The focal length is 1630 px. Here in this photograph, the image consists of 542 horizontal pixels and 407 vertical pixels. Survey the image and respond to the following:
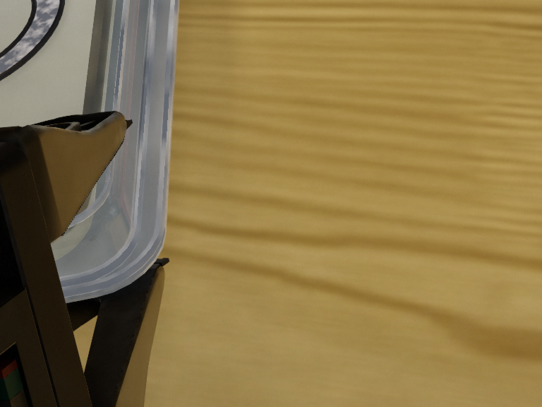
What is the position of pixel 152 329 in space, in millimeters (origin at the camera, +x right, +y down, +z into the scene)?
(-23, 25, 322)

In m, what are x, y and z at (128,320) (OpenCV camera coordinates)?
(-0.028, 0.022, 0.315)

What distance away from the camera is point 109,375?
294 millimetres

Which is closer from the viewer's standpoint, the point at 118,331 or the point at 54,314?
the point at 54,314

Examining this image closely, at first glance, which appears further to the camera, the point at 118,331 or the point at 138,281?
the point at 138,281

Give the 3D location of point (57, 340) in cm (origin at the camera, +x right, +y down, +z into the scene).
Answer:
(-3.4, 2.2, 26.2)

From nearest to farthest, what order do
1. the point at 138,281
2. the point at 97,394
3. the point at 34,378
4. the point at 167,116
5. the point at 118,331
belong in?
the point at 34,378, the point at 97,394, the point at 118,331, the point at 138,281, the point at 167,116

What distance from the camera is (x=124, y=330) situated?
1.020 feet

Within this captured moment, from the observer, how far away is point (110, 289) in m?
0.325

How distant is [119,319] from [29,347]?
0.203 ft

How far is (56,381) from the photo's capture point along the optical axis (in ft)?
0.856

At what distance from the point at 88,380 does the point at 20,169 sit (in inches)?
2.13

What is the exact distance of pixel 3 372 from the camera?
0.250 metres

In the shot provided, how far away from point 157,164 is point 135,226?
0.021 m

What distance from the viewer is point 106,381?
29.2cm

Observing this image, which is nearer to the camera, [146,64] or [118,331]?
[118,331]

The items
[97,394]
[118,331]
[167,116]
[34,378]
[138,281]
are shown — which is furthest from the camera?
[167,116]

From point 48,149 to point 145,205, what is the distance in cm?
7.5

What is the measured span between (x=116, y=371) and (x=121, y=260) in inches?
1.50

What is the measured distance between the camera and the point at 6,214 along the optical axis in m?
0.252

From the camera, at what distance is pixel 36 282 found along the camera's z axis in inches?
10.13

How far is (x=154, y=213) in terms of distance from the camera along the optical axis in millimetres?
338

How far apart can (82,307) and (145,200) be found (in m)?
0.026
